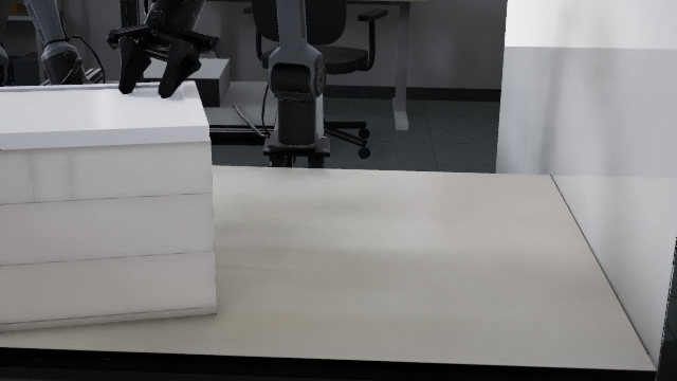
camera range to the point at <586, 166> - 52.1 in
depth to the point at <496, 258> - 48.5 in
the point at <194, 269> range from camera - 40.7 in
